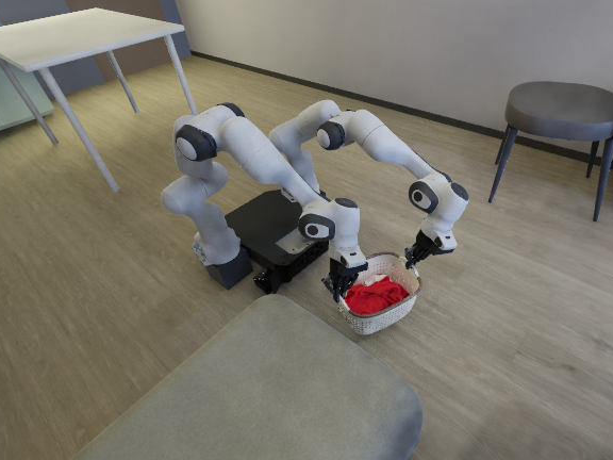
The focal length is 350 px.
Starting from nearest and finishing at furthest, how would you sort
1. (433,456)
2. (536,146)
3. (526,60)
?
(433,456) < (526,60) < (536,146)

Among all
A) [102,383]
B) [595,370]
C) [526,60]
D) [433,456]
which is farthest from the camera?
[526,60]

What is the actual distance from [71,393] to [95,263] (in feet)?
2.177

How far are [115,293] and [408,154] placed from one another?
1367mm

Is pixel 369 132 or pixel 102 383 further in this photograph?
pixel 102 383

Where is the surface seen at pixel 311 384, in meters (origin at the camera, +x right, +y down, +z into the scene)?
(0.015, 0.367, 0.840)

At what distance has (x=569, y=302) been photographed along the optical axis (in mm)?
1260

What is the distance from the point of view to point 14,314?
1.630m

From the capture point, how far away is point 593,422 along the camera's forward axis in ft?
3.168

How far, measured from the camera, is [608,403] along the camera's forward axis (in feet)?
3.261

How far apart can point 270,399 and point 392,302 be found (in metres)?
0.574

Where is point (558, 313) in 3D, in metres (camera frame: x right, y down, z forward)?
(0.953, 0.316, 1.236)

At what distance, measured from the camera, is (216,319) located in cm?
145.2

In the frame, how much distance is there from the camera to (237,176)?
7.334 feet

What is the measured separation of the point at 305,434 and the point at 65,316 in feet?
4.210

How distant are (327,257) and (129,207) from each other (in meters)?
1.230

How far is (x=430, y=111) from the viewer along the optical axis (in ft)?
8.105

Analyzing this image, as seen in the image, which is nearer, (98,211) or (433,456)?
(433,456)

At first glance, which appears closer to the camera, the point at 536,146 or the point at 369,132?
the point at 369,132

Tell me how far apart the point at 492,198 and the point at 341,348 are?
1.281m

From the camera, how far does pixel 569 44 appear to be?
167.7 cm

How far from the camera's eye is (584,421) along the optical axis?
97.2cm

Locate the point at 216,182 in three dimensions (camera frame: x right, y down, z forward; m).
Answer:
(-0.311, -0.168, 1.296)
